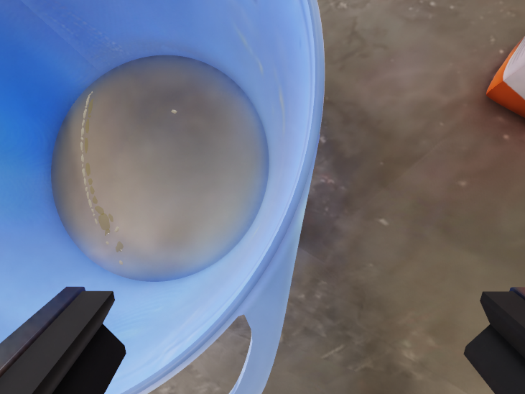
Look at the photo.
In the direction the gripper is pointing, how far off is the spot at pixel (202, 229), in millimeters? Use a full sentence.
The gripper's remaining advance to be level with the spot at pixel (202, 229) is 182 millimeters.
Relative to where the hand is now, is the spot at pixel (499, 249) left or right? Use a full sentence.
Relative to the end effector, the spot at pixel (499, 249) falls on the right.
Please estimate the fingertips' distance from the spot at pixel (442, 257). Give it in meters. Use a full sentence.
The distance from the fingertips to the spot at pixel (442, 257) is 0.247 meters.
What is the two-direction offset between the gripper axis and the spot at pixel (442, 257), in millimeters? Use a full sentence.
The sideways and vertical offset from the gripper's axis to the spot at pixel (442, 257) is 162 millimeters to the right and 87 millimeters down.
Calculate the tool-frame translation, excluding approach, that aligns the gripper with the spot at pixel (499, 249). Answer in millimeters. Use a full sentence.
The alignment correction needed for the spot at pixel (499, 249) in the tool frame is 212 millimeters to the right and 77 millimeters down.
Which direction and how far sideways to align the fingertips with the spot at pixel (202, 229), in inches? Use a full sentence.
The lateral move that lines the hand up with the spot at pixel (202, 229) is 2.7 inches to the left.
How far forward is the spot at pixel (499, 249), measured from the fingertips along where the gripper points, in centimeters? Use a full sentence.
The forward offset of the spot at pixel (499, 249) from the gripper's fingertips along the gripper's axis is 16.4 centimeters.
